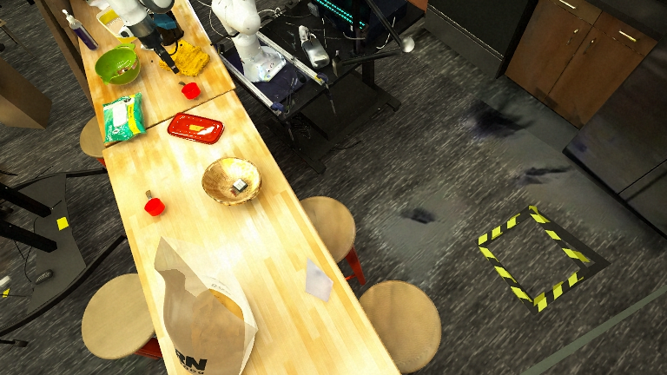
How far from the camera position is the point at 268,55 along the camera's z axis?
176.6cm

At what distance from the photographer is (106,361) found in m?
2.026

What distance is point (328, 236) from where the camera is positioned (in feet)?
5.128

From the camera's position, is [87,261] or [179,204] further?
[87,261]

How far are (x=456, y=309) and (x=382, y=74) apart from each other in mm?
1824

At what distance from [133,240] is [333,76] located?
3.833ft

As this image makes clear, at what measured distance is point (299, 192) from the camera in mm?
2432

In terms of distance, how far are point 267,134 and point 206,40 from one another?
0.991 m

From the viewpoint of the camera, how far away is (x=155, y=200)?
1.334m

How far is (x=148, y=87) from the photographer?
5.388 feet

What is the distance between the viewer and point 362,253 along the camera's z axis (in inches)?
86.46

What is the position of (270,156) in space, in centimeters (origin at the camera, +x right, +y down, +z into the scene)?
(-24.5, -12.0, 140.8)

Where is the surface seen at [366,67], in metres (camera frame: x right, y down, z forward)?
(0.233, -0.838, 2.515)

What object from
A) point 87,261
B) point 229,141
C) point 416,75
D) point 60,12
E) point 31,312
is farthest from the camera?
point 416,75

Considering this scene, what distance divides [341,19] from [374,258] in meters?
1.353

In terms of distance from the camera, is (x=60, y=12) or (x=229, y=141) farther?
(x=60, y=12)

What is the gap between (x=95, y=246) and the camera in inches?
93.14
